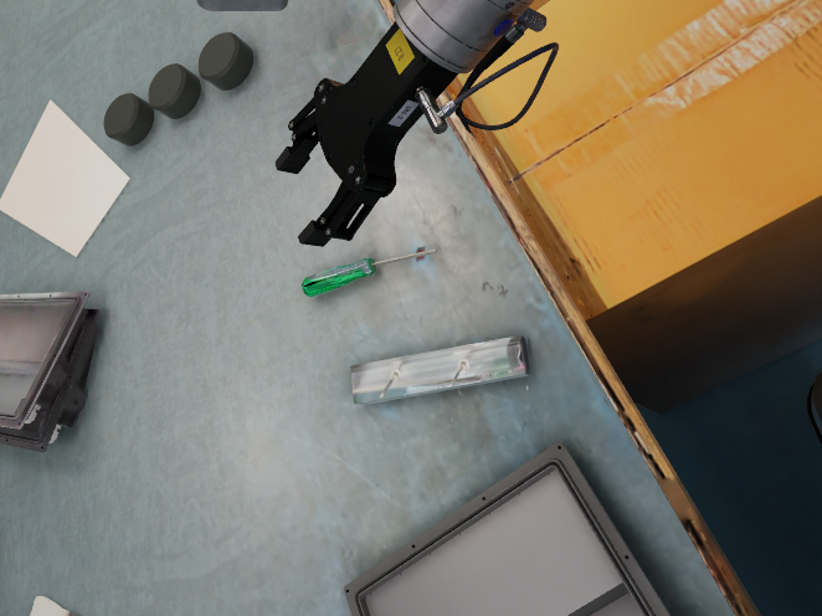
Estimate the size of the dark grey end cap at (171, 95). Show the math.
Actual span ≈ 6.6 cm
Edges: (161, 113), (187, 69)
Apparent span = √((187 - 161)² + (113 - 69)²) = 51 px
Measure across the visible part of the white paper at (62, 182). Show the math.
Actual span ≈ 15.9 cm
Edges: (33, 230), (90, 139)
Apparent span = √((90 - 33)² + (230 - 139)²) = 107 px
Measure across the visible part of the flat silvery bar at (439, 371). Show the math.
Actual span ≈ 3.4 cm
Edges: (436, 350), (443, 390)
Apparent span = √((443 - 436)² + (390 - 350)²) = 41 px
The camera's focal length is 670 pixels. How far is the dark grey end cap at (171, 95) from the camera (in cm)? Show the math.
Depth = focal length × actual span / apparent span = 670 × 6.6 / 51 = 86.7 cm
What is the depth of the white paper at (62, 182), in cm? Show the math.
Depth = focal length × actual span / apparent span = 670 × 15.9 / 107 = 99.6 cm
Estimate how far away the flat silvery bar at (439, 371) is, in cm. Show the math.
Depth = focal length × actual span / apparent span = 670 × 3.4 / 41 = 55.6 cm
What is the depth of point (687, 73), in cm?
62.0
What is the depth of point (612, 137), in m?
0.64
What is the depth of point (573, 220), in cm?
63.4
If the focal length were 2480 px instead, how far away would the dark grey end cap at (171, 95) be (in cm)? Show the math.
Depth = focal length × actual span / apparent span = 2480 × 6.6 / 51 = 320.9 cm
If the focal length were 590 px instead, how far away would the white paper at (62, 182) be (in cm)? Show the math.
Depth = focal length × actual span / apparent span = 590 × 15.9 / 107 = 87.7 cm
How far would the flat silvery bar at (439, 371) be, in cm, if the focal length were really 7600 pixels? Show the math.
Depth = focal length × actual span / apparent span = 7600 × 3.4 / 41 = 630.2 cm
